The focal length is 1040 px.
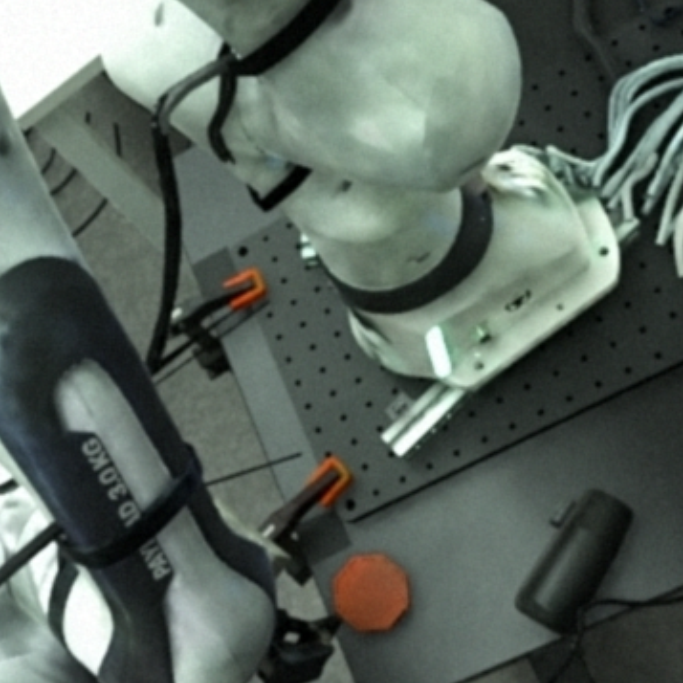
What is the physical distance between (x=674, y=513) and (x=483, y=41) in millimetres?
450

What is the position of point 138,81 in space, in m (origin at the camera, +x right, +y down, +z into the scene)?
(-0.117, -0.147, 0.603)

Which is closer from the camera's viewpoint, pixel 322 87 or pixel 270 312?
pixel 322 87

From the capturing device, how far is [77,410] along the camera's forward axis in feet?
1.202

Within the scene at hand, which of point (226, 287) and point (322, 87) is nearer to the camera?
point (322, 87)

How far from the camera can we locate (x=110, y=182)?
1490mm

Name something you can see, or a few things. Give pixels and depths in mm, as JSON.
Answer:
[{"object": "orange octagonal lid", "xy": [362, 605], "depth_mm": 859}, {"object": "coiled grey cable", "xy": [647, 154], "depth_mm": 888}]

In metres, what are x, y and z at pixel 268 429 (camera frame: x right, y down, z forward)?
(-0.068, 0.082, 0.951)

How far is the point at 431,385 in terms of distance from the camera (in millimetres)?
906

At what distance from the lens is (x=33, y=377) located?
1.142 ft

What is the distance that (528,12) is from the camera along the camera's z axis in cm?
102.5

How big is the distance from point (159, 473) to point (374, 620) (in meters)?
0.491

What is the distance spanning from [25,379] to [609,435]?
1.998ft

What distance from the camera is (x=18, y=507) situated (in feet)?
1.609

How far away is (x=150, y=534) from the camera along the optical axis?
0.404 m

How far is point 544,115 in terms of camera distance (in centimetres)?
96.7

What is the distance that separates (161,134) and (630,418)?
0.506 m
